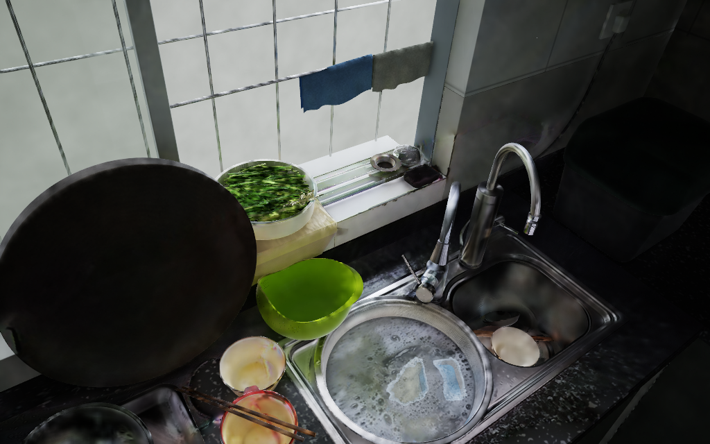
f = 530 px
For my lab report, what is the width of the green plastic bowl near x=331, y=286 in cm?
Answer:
21.8
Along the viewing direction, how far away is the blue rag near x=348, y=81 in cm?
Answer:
108.1
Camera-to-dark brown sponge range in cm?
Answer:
124.5
